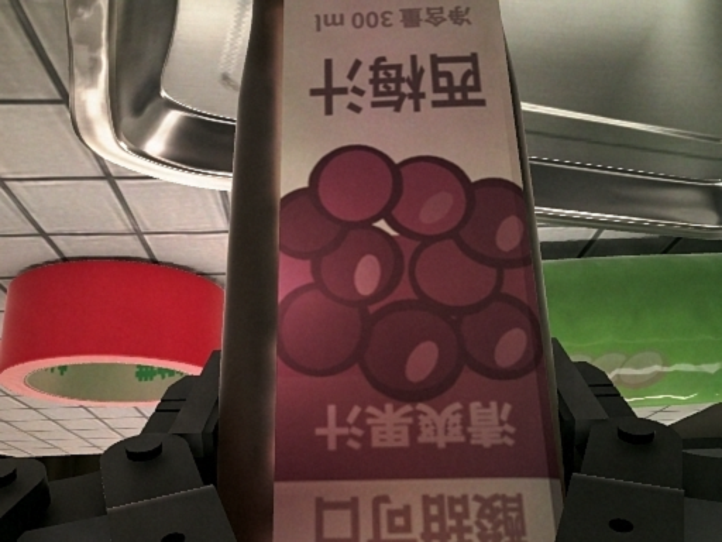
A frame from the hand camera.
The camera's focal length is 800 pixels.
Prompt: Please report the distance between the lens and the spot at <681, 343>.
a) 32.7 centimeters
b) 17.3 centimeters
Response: a

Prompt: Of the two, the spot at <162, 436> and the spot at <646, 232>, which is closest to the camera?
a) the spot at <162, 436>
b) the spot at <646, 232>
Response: a

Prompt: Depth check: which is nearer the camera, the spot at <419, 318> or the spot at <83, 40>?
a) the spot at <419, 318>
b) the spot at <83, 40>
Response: a

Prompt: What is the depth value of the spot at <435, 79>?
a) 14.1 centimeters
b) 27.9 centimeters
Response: a

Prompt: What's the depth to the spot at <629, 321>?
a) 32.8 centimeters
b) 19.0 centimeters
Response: a

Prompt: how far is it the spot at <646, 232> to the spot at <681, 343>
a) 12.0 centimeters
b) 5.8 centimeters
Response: b

